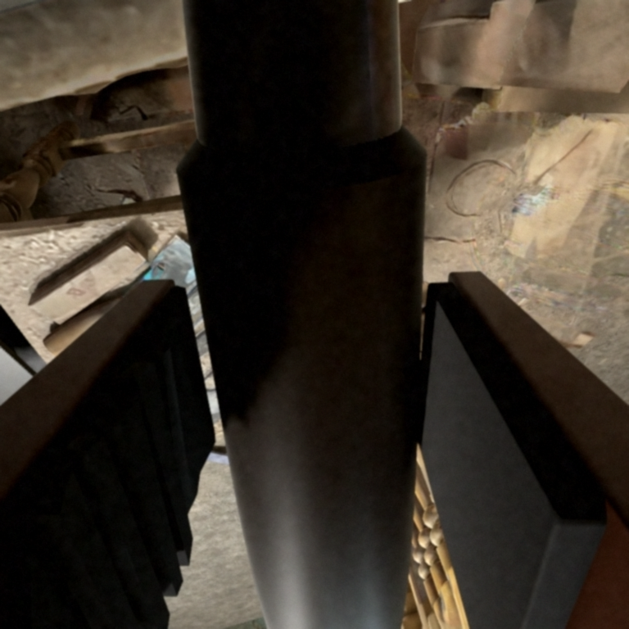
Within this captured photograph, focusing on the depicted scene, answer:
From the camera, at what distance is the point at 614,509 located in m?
0.025

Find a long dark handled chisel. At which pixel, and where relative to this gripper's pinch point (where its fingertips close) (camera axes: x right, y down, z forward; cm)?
(335, 206), offset (0.2, -1.6, -2.6)

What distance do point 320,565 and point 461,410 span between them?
0.036 meters

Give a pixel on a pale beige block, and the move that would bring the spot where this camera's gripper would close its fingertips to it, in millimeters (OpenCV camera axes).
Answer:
(119,251), offset (-199, -71, 381)

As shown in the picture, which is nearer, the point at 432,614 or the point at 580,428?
the point at 580,428

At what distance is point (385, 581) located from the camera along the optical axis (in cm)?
7.0

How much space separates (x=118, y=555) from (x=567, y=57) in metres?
0.687

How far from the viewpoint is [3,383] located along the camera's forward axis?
584mm

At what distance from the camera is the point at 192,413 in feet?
0.191

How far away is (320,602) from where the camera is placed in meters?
0.068

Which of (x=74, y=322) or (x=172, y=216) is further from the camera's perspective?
(x=74, y=322)

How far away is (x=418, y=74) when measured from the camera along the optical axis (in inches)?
27.76

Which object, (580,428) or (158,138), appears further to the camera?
(158,138)

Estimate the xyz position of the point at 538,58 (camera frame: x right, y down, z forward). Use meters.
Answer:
(0.286, -0.327, 0.557)

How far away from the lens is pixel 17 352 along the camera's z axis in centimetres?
66.7

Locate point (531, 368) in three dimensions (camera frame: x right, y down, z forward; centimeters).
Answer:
(1.9, 0.5, 3.7)

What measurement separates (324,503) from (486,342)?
0.097 feet

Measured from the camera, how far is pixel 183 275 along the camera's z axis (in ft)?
1.617

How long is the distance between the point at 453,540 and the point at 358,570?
0.023 meters
